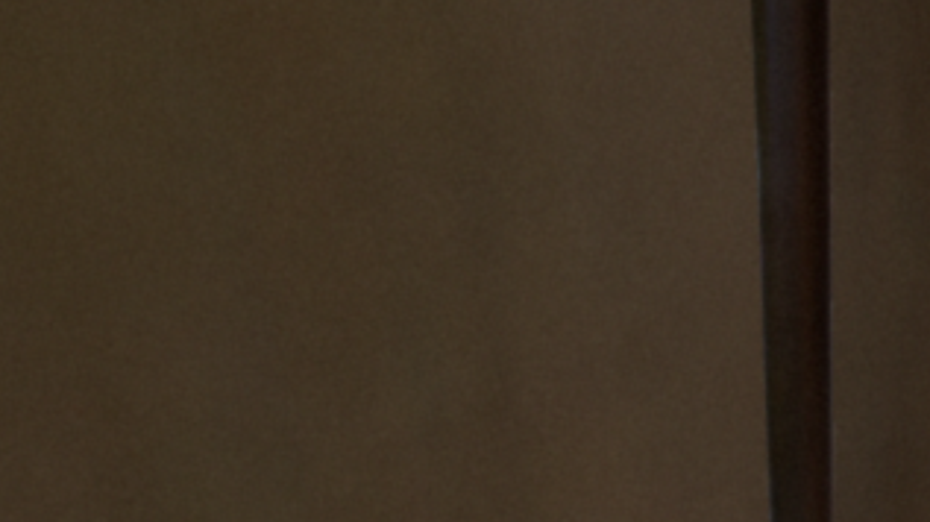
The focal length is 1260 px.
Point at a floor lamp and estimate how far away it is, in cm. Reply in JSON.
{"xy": [781, 1], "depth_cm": 24.7}
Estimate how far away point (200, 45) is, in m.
0.40
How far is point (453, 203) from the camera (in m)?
0.47
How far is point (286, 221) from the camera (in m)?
0.43
